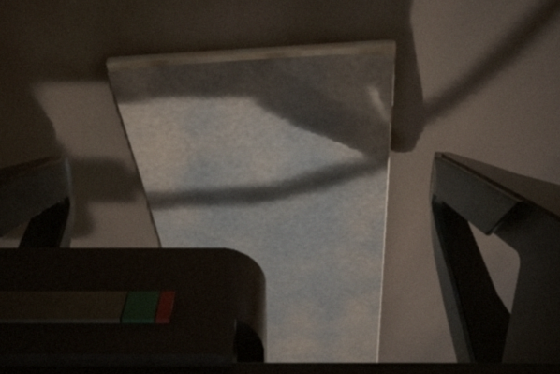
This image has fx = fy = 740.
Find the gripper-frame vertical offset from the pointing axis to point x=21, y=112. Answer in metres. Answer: 0.016 metres up
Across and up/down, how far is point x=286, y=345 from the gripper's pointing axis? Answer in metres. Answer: 0.008 metres right / 0.086 metres down
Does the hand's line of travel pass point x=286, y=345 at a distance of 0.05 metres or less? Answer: no
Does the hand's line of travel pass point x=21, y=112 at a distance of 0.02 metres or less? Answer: no
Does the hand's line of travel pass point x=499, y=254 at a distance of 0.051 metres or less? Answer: no
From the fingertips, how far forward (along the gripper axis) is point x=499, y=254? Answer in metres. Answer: 0.029 metres
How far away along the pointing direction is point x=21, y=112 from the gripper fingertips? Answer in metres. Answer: 0.007 metres
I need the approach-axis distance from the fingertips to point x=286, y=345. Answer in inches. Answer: 1.5 inches
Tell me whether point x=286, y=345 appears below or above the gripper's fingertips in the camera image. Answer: below
